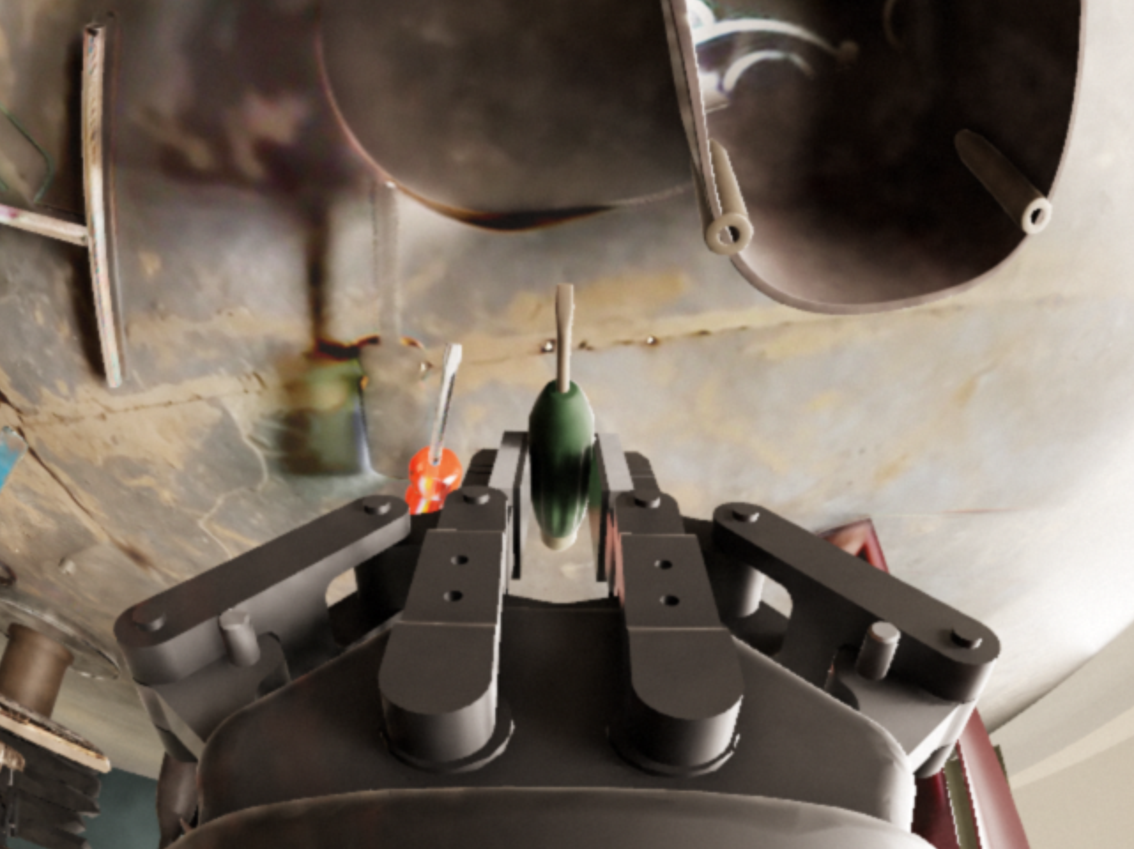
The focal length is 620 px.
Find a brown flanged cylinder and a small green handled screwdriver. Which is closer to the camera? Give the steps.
Brown flanged cylinder: pixel (50, 646), depth ≈ 55.2 cm
Small green handled screwdriver: pixel (556, 487), depth ≈ 15.4 cm
Depths: 15.4 < 55.2
Answer: small green handled screwdriver
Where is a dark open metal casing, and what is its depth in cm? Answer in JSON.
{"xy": [933, 62], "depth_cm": 17.1}
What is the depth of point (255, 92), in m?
0.189
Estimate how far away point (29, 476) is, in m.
0.356
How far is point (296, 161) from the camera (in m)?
0.210
